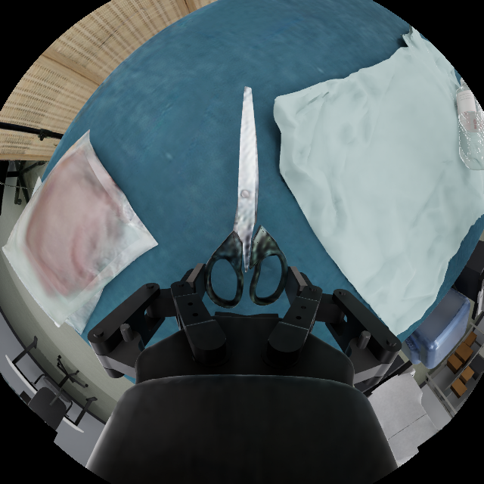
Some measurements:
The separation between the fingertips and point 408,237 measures 0.238 m.
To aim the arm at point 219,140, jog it 0.029 m to the left and 0.125 m up.
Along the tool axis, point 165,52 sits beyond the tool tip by 0.058 m.
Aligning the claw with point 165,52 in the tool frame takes 0.106 m to the left and 0.272 m up.
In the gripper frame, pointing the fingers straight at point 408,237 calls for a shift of 0.231 m to the right and 0.023 m up.
